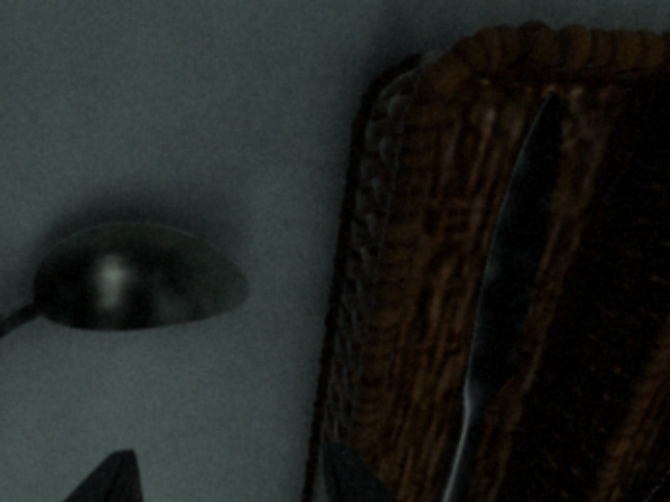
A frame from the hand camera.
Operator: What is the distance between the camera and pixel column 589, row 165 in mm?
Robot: 221
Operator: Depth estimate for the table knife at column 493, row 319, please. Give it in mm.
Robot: 236
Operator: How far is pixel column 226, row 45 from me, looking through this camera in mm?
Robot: 189
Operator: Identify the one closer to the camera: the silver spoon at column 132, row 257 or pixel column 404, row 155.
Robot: pixel column 404, row 155
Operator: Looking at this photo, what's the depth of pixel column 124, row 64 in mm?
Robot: 185
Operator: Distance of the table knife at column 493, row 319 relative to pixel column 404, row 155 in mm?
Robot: 95
